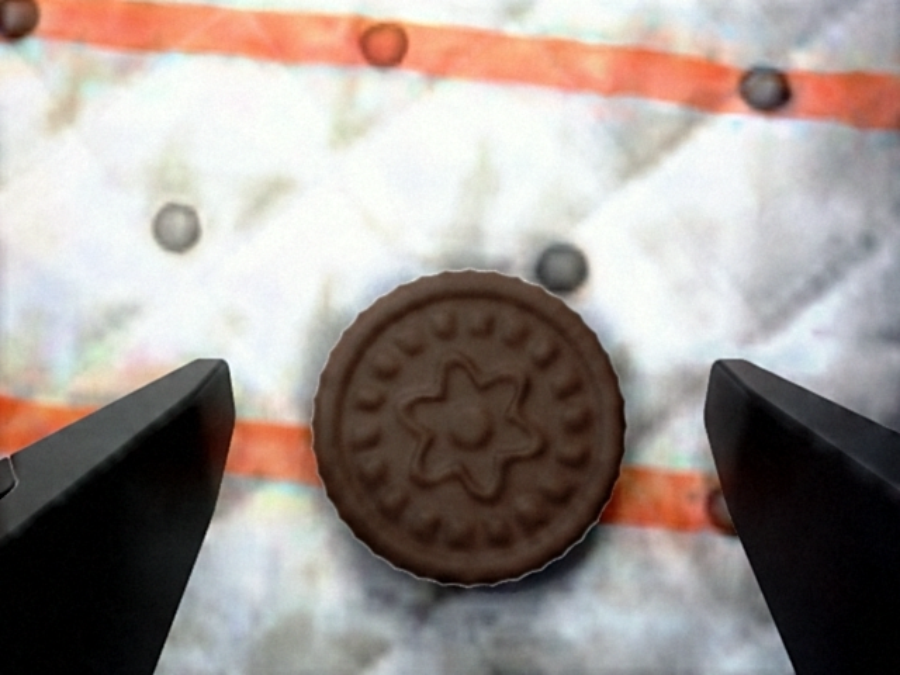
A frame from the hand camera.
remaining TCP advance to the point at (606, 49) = 1.8 inches
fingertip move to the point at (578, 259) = right 0.7 inches, up 0.4 inches and forward 1.0 inches
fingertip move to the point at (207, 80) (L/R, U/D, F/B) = left 1.7 inches, up 1.4 inches and forward 1.6 inches
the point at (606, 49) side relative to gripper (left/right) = right
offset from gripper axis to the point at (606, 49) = right 0.9 inches and up 1.6 inches
